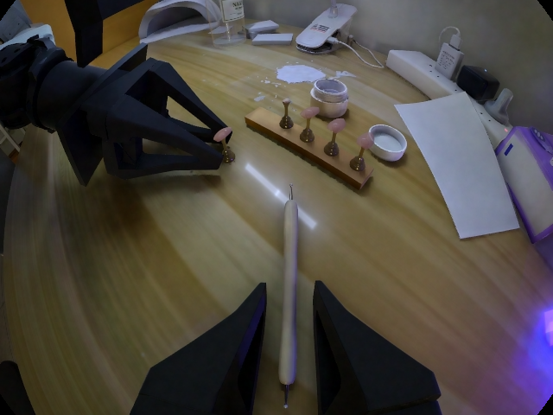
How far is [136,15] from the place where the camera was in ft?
1.44

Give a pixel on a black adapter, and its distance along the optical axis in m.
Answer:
[486, 81], 0.150 m

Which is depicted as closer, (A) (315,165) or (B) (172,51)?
(A) (315,165)

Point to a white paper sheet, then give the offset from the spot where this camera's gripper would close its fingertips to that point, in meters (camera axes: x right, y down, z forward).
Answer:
(455, 125), offset (0.174, -0.125, 0.060)

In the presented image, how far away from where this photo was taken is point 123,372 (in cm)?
9.0

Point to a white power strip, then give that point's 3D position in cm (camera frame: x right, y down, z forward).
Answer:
(430, 84), at (18.3, -14.6, 20.1)

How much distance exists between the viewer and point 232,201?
0.15 metres

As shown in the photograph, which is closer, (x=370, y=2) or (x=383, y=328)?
(x=383, y=328)

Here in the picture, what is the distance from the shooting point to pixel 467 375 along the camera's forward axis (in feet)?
0.26

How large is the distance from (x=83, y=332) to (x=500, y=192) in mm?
354

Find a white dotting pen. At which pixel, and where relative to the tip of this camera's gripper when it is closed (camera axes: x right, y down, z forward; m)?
(288, 373), offset (-0.001, 0.035, -0.023)

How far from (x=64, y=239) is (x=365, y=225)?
238 millimetres

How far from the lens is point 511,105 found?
0.595ft

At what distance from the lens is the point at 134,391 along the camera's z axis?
85 mm

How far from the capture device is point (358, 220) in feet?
0.45

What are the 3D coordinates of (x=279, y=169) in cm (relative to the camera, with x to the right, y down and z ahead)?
(0.2, -2.7, 16.1)

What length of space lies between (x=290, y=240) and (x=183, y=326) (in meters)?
0.08

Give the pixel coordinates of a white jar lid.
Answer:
[389,147]

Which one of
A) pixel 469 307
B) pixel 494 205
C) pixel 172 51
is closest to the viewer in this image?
pixel 469 307

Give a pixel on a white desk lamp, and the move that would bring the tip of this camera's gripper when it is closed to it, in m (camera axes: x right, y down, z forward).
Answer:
[317,30], offset (0.053, -0.299, 0.149)

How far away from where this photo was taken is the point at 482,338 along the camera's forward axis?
8.8 cm

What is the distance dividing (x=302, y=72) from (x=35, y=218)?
35.0cm

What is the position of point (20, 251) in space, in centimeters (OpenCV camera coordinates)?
(-27.1, 4.6, 12.9)
